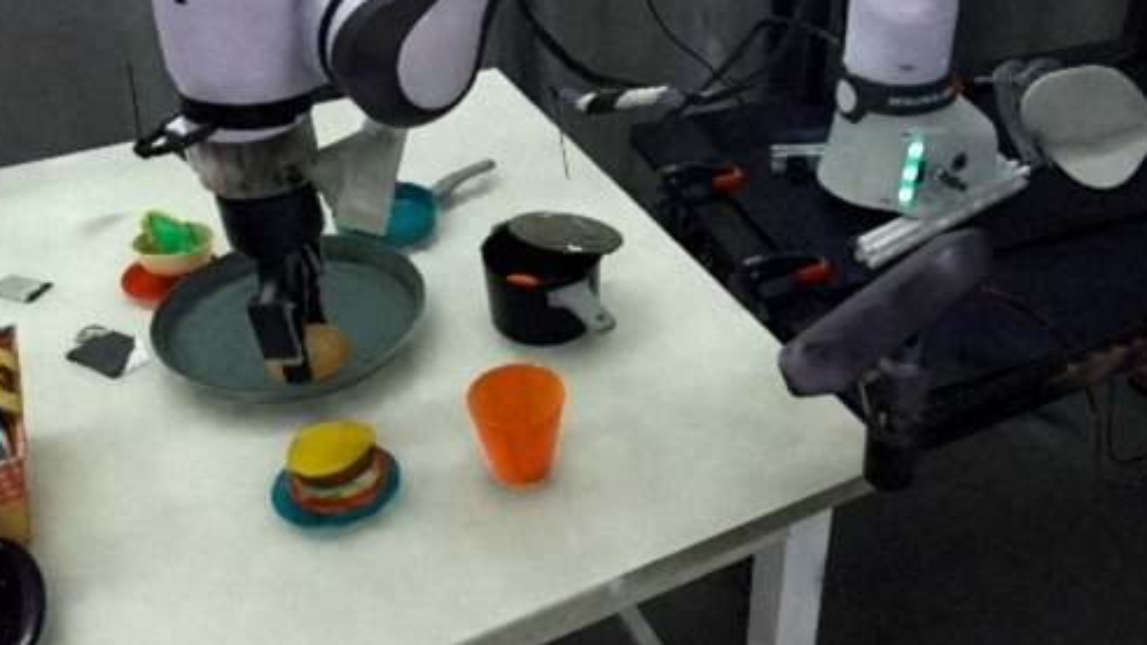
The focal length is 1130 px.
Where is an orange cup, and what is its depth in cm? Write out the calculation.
Pixel: (526, 400)
Edges: (516, 365), (516, 486)
Size in the image = 486 − 365 = 121 px
Real size ≈ 9.9 cm
Distance from the camera = focal length × real size / size in the image = 1130 × 9.9 / 121 = 92.5 cm
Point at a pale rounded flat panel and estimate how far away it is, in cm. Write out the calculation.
Pixel: (1094, 111)
Edges: (1046, 74), (1137, 165)
Size in the image = √((1137 − 1046)² + (165 − 74)²) = 129 px
Real size ≈ 16.2 cm
Distance from the camera = focal length × real size / size in the image = 1130 × 16.2 / 129 = 141.9 cm
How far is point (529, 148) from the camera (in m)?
1.41
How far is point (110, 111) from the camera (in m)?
1.91
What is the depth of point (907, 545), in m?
1.90
